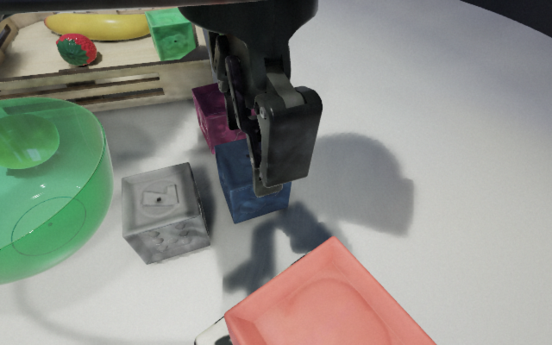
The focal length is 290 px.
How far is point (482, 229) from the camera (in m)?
0.273
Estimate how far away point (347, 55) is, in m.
0.472
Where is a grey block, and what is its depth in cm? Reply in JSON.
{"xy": [166, 220], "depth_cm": 21.0}
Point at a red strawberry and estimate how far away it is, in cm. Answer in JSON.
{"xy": [78, 44], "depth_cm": 39.3}
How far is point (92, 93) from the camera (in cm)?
34.1
